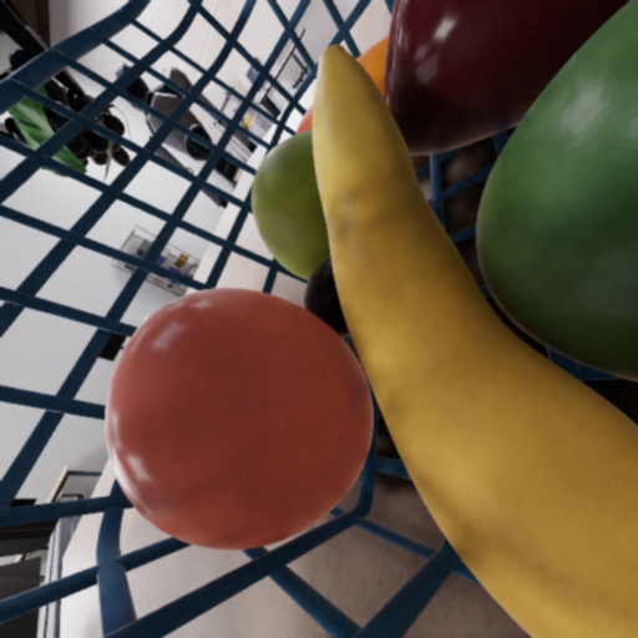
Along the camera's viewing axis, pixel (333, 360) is 0.072 m out.
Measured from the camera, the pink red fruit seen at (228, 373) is 0.056 m away.
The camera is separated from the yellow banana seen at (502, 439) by 0.036 m.
